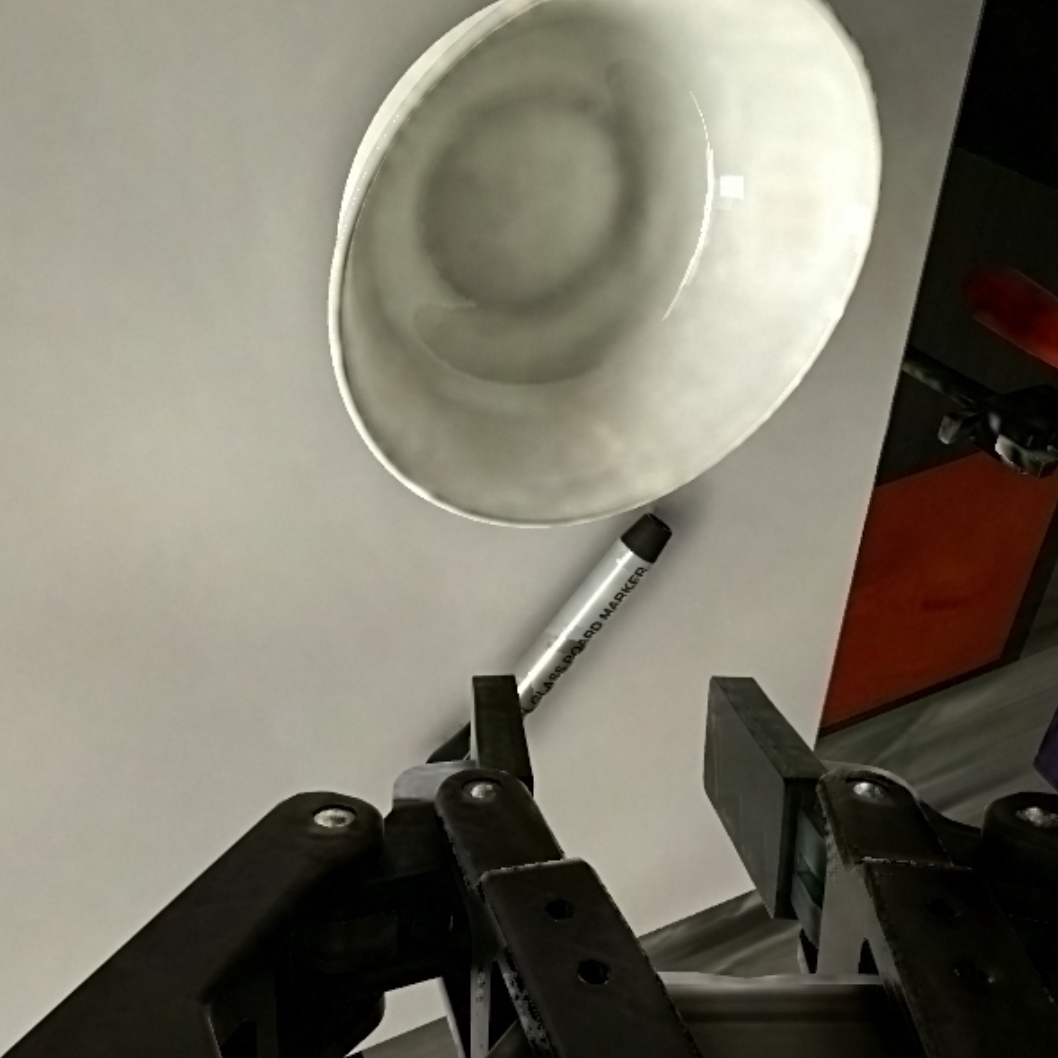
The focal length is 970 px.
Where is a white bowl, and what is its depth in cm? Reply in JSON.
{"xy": [670, 266], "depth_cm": 25.7}
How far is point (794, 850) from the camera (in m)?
0.131
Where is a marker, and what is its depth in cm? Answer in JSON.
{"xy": [581, 615], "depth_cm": 34.2}
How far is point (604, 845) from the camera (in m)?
0.467
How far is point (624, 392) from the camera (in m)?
0.260
